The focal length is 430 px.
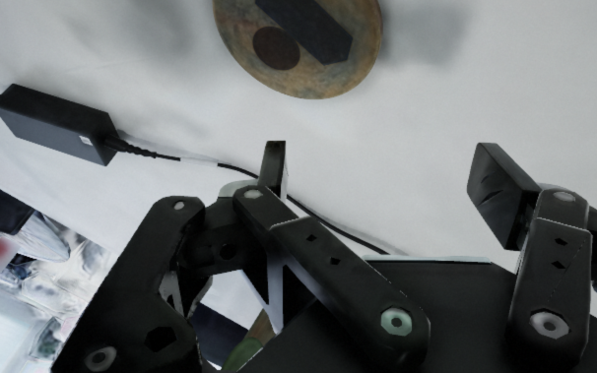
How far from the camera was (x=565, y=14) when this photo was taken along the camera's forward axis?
195 millimetres

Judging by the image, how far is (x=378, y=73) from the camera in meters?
0.255

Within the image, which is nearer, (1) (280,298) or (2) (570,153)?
(1) (280,298)

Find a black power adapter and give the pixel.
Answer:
[33, 126]

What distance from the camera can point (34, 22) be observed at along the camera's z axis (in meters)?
0.324

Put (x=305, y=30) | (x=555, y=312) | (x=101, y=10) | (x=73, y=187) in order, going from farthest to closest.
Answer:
1. (x=73, y=187)
2. (x=101, y=10)
3. (x=305, y=30)
4. (x=555, y=312)

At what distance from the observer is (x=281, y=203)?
4.41 inches

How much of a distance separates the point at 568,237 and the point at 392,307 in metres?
0.048

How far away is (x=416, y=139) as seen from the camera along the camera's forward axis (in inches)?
11.33

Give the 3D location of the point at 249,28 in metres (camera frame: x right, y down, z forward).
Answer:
(-0.028, -0.092, 0.247)

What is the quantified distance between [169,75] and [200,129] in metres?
0.057

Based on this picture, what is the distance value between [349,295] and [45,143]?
1.412 ft

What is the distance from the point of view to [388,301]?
7.5cm

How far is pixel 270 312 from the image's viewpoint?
0.362ft

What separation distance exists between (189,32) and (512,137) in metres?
0.214

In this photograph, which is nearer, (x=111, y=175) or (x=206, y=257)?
(x=206, y=257)

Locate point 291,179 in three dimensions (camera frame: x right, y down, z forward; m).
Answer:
(-0.007, -0.006, 0.378)

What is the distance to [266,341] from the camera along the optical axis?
0.587 meters
